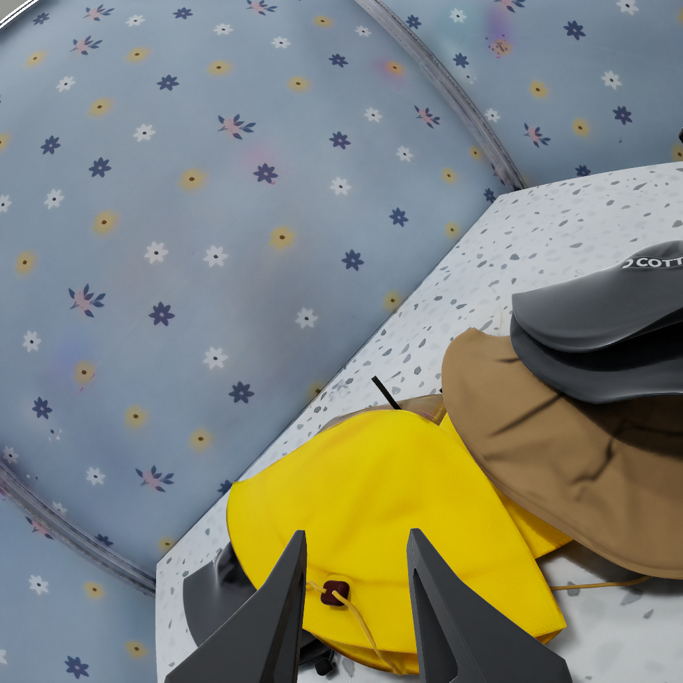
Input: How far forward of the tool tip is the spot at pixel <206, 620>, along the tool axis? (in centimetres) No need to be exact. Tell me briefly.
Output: 8 cm in the pointing direction.
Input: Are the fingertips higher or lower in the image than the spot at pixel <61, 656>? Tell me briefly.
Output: The fingertips are higher in the image.
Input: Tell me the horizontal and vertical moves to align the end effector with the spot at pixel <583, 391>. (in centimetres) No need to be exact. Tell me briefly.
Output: That's 15 cm to the right and 1 cm up.
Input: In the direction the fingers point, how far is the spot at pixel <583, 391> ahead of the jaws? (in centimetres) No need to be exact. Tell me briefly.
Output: 8 cm ahead.
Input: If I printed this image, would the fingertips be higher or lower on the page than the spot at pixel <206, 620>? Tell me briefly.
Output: The fingertips are higher in the image.
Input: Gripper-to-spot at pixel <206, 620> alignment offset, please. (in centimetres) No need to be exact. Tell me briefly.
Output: You'd go 17 cm to the left and 32 cm down.
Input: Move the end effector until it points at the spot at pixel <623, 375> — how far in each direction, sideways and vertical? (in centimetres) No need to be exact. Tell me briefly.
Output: Just 17 cm to the right and 3 cm up.
